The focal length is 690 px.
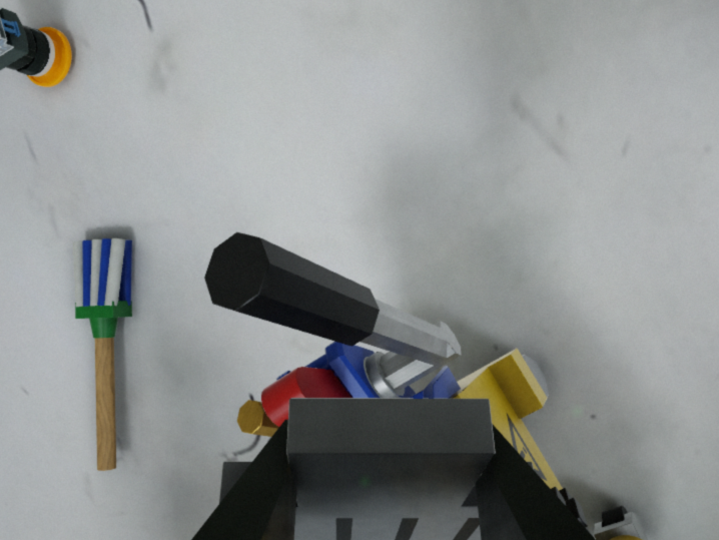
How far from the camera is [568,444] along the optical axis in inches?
14.73

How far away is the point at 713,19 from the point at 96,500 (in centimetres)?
49.0

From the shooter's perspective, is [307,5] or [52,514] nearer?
[307,5]

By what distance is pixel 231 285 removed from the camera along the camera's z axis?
16.0 cm

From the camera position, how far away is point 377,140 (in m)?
0.408

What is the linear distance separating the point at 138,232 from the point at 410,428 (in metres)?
0.412

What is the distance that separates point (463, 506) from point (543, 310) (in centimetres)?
27.3

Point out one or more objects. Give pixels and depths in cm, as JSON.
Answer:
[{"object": "mop", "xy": [103, 293], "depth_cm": 45.8}, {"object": "yellow button", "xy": [12, 39], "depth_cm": 43.8}]

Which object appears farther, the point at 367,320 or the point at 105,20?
the point at 105,20

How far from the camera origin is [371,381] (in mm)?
261

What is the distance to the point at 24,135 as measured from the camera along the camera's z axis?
0.504 m

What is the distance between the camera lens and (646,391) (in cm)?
35.9

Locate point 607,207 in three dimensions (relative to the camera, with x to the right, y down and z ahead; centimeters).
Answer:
(13.2, -3.3, 36.3)

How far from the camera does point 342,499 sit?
11.2 cm

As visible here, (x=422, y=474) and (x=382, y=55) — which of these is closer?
(x=422, y=474)

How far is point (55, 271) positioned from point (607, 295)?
0.377m

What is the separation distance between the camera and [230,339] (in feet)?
1.469

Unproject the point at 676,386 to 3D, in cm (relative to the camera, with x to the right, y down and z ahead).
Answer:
(16.4, 6.0, 35.4)
